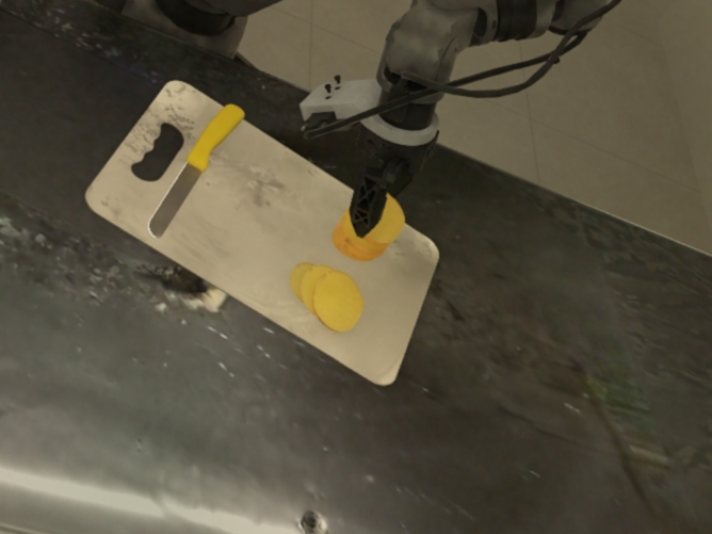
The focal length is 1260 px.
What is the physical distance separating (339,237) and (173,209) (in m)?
0.16

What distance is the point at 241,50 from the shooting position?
2.68 m

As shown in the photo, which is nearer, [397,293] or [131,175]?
[131,175]

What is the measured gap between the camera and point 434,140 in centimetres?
109.7

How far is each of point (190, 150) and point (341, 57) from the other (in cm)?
173.0

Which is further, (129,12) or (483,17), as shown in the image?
(129,12)

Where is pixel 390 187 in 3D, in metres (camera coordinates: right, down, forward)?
(0.032, -0.075, 1.182)

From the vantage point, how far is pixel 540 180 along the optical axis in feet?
9.64

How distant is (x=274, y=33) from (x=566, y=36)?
5.905 ft

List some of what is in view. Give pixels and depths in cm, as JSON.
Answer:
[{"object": "yellow handled knife", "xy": [176, 192], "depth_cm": 110.9}, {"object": "potato slice", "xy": [334, 287], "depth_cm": 111.8}]

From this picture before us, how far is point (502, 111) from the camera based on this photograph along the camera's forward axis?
3033mm

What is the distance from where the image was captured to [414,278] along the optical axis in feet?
3.93

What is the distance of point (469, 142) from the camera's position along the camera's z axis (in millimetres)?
2888

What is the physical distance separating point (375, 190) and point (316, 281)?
10.0cm

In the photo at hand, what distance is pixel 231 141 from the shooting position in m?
1.19

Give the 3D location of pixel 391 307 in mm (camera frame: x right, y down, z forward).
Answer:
(33, 37, 1160)

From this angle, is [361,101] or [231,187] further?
[231,187]

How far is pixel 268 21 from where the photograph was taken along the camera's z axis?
278.4 centimetres
